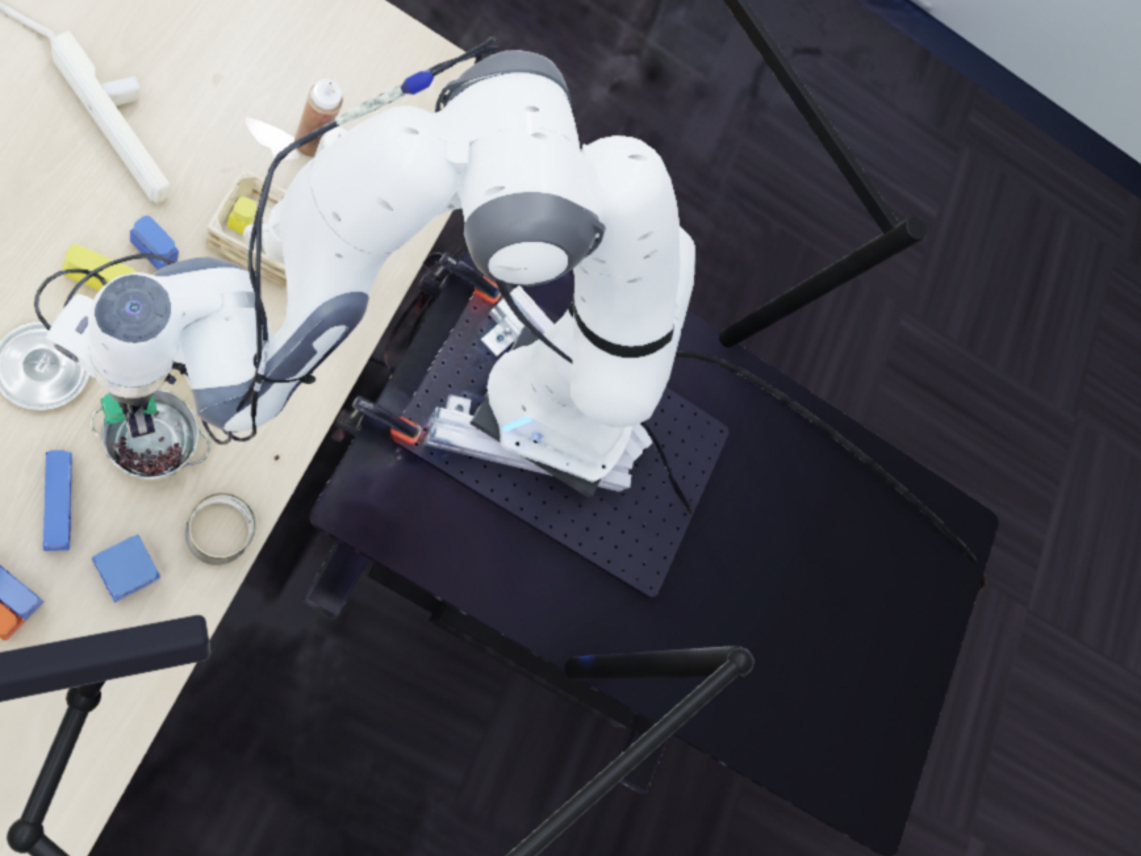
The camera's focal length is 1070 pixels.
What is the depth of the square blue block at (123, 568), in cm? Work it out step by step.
Real span ≈ 6.3 cm
Edges: (102, 579), (149, 556)
Apparent span = sqrt((149 - 102)^2 + (579 - 556)^2) = 52 px
Depth = focal length * real span / apparent span = 1070 * 6.3 / 52 = 129.6 cm
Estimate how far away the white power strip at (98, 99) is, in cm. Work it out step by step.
Real span ≈ 26.9 cm
Edges: (54, 37), (168, 198)
Apparent span = sqrt((168 - 54)^2 + (198 - 37)^2) = 197 px
Depth = focal length * real span / apparent span = 1070 * 26.9 / 197 = 146.1 cm
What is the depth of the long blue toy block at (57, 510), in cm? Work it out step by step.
Real span ≈ 12.8 cm
Edges: (56, 550), (59, 449)
Apparent span = sqrt((59 - 56)^2 + (550 - 449)^2) = 101 px
Depth = focal length * real span / apparent span = 1070 * 12.8 / 101 = 135.6 cm
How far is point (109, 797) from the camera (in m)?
1.32
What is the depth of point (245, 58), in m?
1.63
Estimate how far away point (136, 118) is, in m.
1.55
